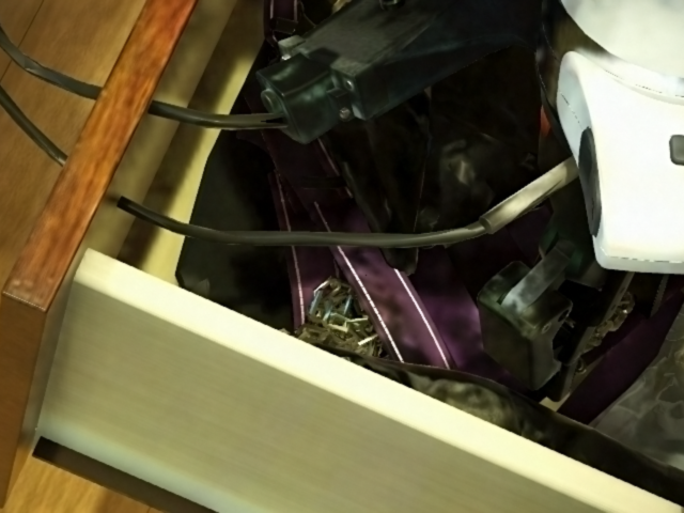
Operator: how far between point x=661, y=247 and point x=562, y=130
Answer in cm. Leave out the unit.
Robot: 7.0
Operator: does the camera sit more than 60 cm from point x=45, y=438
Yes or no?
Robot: yes
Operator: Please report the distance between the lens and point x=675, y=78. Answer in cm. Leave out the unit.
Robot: 58.0
